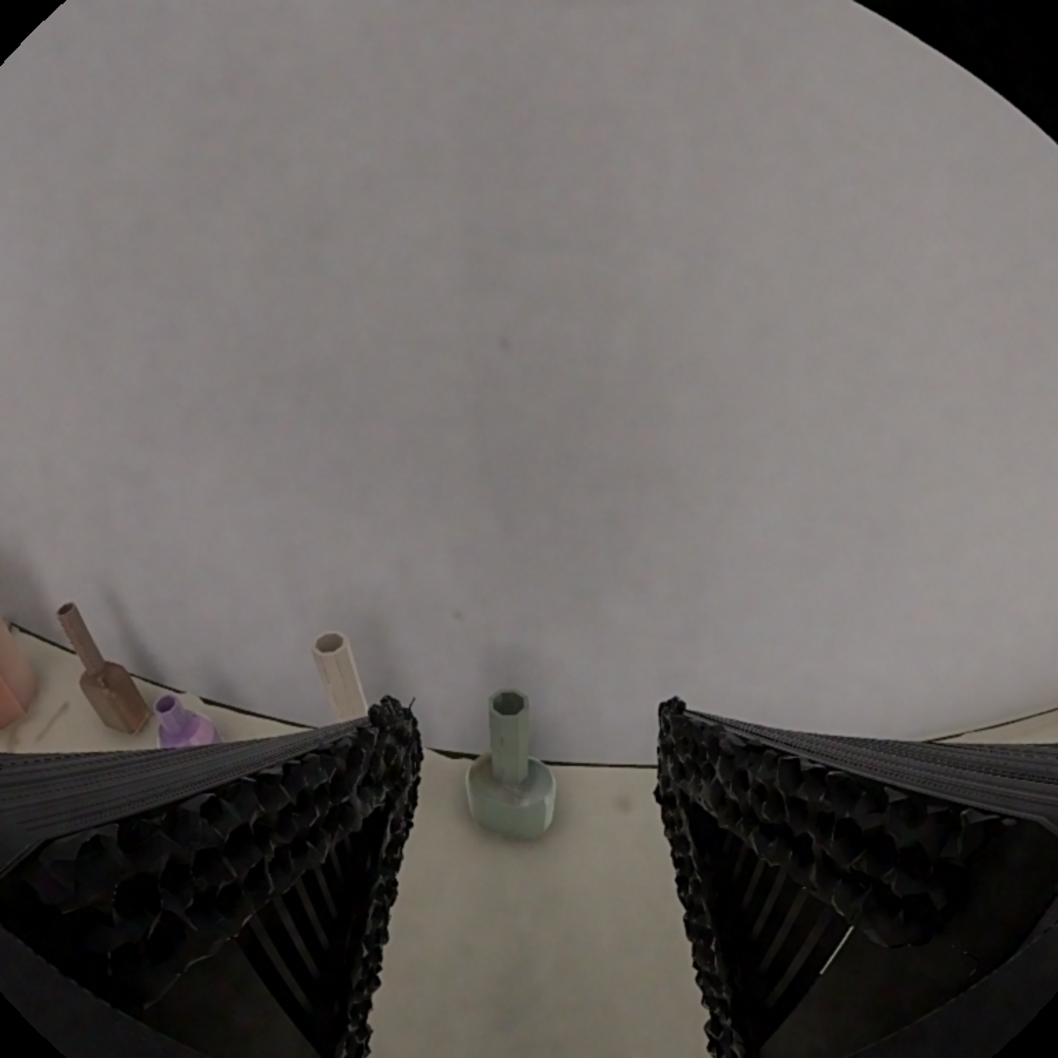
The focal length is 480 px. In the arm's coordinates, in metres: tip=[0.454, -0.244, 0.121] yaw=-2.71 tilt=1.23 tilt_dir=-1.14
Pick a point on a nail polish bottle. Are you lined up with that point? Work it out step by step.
Nail polish bottle: pixel (347, 695)
Spot straight below the gripper: (528, 910)
Offset right in the image ≈ -0.059 m
Offset up in the image ≈ 0.042 m
Image right, in the arm's axes = (cos(yaw), sin(yaw)) = (cos(-2.71), sin(-2.71)) = (-0.908, -0.418)
Image up, in the arm's axes = (-sin(yaw), cos(yaw)) = (0.418, -0.908)
Move = offset right × image right + offset up × image up = -0.059 × (-0.908, -0.418) + 0.042 × (0.418, -0.908) = (0.071, -0.013) m
Goal = tip + move = (0.454, -0.244) + (0.071, -0.013) = (0.525, -0.257) m
Length of the move = √(0.071² + (-0.013)²) = 0.072 m
Lined up (within 0.02 m)? 0.072 ≥ 0.02, so no
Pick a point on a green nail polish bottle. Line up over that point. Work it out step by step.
Green nail polish bottle: pixel (518, 796)
Spot straight below the gripper: (528, 910)
Offset right in the image ≈ -0.004 m
Offset up in the image ≈ 0.034 m
Image right, in the arm's axes = (cos(yaw), sin(yaw)) = (cos(-2.71), sin(-2.71)) = (-0.908, -0.418)
Image up, in the arm's axes = (-sin(yaw), cos(yaw)) = (0.418, -0.908)
Move = offset right × image right + offset up × image up = -0.004 × (-0.908, -0.418) + 0.034 × (0.418, -0.908) = (0.018, -0.029) m
Goal = tip + move = (0.454, -0.244) + (0.018, -0.029) = (0.472, -0.273) m
Length of the move = √(0.018² + (-0.029)²) = 0.034 m
Lined up to begin with (within 0.02 m)? 0.034 ≥ 0.02, so no
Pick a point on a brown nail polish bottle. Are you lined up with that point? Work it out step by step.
Brown nail polish bottle: pixel (106, 683)
Spot straight below the gripper: (528, 910)
Offset right in the image ≈ -0.211 m
Offset up in the image ≈ 0.055 m
Image right, in the arm's axes = (cos(yaw), sin(yaw)) = (cos(-2.71), sin(-2.71)) = (-0.908, -0.418)
Image up, in the arm's axes = (-sin(yaw), cos(yaw)) = (0.418, -0.908)
Move = offset right × image right + offset up × image up = -0.211 × (-0.908, -0.418) + 0.055 × (0.418, -0.908) = (0.215, 0.038) m
Goal = tip + move = (0.454, -0.244) + (0.215, 0.038) = (0.669, -0.206) m
Length of the move = √(0.215² + 0.038²) = 0.218 m
Lined up (within 0.02 m)? 0.218 ≥ 0.02, so no
